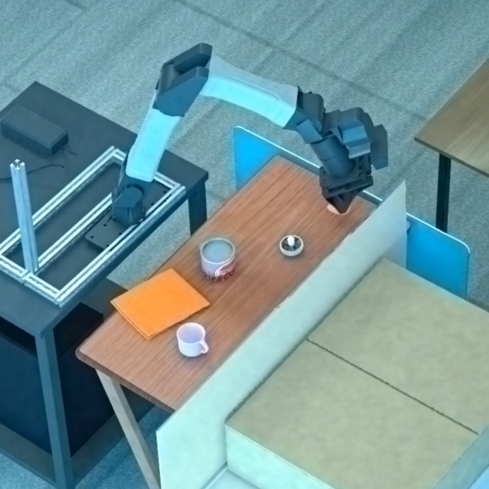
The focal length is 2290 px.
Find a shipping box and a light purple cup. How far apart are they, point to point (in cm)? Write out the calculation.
Shipping box: pixel (355, 418), depth: about 413.4 cm
Light purple cup: pixel (187, 335), depth: about 430.7 cm
Gap in the image plane: about 33.1 cm
Depth gap = 430.7 - 413.4 = 17.3 cm
Total distance = sqrt(gap in the image plane^2 + depth gap^2) = sqrt(33.1^2 + 17.3^2) = 37.3 cm
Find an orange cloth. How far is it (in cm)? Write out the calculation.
Pixel: (146, 315)
Edges: (128, 321), (190, 285)
Apparent size = sqrt((190 - 128)^2 + (321 - 285)^2) = 72 px
Real size: about 14.4 cm
Depth = focal length * real size / apparent size = 2290 * 14.4 / 72 = 458.0 cm
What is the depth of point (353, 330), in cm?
426.9
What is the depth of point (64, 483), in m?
4.780
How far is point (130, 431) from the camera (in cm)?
442.1
